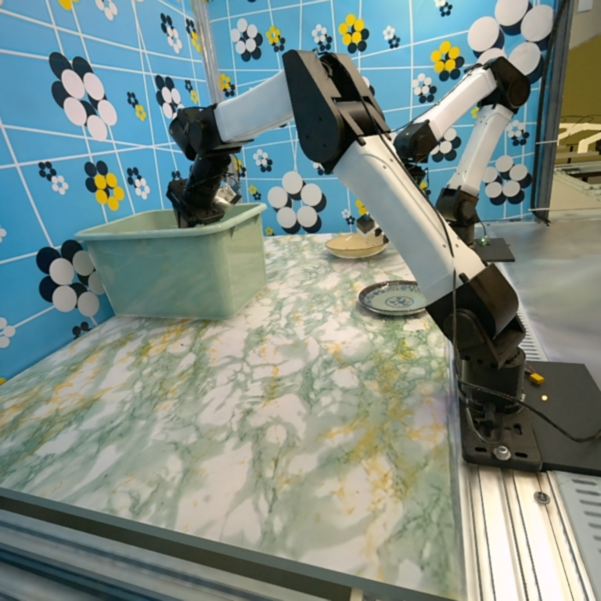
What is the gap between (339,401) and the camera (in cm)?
49.2

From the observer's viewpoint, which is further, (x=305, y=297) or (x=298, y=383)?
(x=305, y=297)

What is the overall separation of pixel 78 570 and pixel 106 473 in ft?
0.31

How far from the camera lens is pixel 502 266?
84.9 centimetres

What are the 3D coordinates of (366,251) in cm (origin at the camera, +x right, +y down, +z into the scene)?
(17.3, -12.8, 99.4)

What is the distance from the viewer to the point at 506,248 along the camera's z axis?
93.3cm

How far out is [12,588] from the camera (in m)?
0.37

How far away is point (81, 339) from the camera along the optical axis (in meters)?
0.77

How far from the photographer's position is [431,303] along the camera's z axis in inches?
16.61

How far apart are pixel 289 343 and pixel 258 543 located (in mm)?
348

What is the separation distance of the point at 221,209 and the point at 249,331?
0.810 feet

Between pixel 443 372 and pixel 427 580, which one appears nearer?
pixel 427 580

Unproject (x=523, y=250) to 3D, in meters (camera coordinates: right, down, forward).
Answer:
(0.542, -0.121, 0.926)

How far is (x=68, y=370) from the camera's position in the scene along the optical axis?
0.66 m

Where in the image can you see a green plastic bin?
(150, 245)

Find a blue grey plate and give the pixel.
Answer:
(412, 302)

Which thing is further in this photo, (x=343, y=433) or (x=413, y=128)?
(x=413, y=128)

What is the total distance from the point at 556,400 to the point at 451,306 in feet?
0.56

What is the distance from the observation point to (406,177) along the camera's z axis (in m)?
0.43
